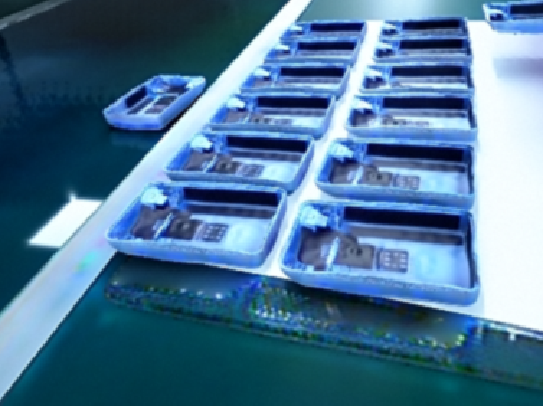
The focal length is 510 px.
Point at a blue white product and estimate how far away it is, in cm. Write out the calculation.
Position in the image: (375, 259)
Opposite edges: (286, 237), (477, 259)
Apparent span = sqrt((477 - 286)^2 + (259 - 237)^2) = 192 px
Real span ≈ 10.1 cm
Depth = focal length * real span / apparent span = 510 * 10.1 / 192 = 26.8 cm
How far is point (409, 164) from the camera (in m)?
0.365
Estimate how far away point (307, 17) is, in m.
0.770
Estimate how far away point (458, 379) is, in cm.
22.4
